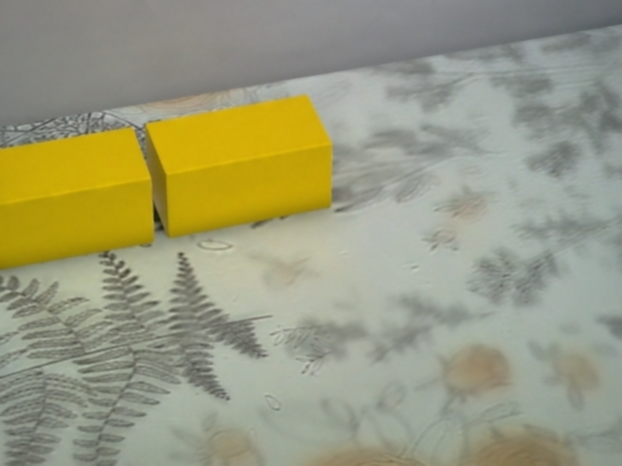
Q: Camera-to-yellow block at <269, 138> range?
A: about 67.0 cm
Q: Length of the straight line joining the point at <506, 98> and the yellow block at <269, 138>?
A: about 9.3 cm
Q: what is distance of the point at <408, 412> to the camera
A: about 62.1 cm
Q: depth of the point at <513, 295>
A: about 65.6 cm
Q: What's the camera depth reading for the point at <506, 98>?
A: about 72.6 cm
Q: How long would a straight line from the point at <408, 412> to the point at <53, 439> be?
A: about 9.5 cm
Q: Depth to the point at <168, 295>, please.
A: about 65.5 cm
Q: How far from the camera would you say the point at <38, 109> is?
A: about 72.6 cm
